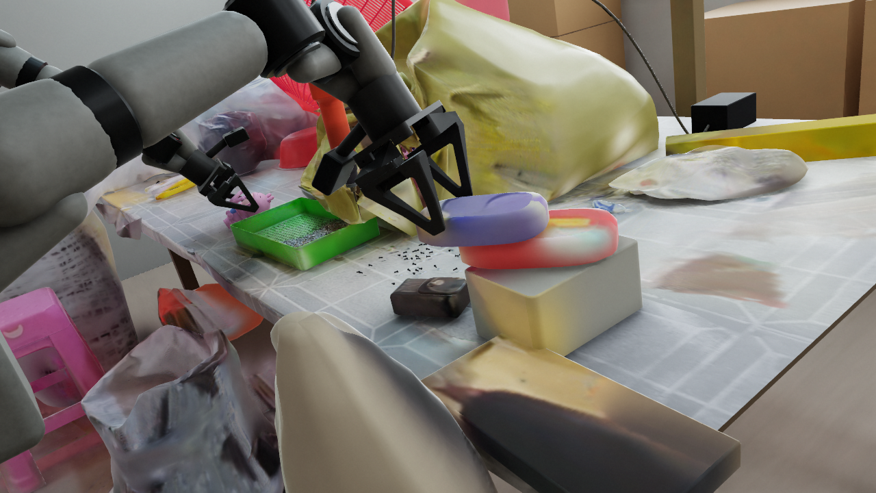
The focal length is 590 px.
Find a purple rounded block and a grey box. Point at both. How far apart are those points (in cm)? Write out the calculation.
Purple rounded block: at (522, 225), depth ≈ 53.5 cm
Grey box: at (576, 296), depth ≈ 53.1 cm
Offset across the image ≈ 7.9 cm
Depth offset = 53.5 − 53.1 = 0.4 cm
Distance = √(offset across the image² + depth offset²) = √(7.9² + 0.4²) = 7.9 cm
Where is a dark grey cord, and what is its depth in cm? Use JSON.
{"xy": [621, 24], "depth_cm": 96.7}
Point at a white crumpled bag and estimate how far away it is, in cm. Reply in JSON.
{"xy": [705, 178], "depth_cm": 79.7}
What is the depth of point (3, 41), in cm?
93.6
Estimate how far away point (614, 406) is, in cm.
43.6
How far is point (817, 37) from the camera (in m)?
1.90
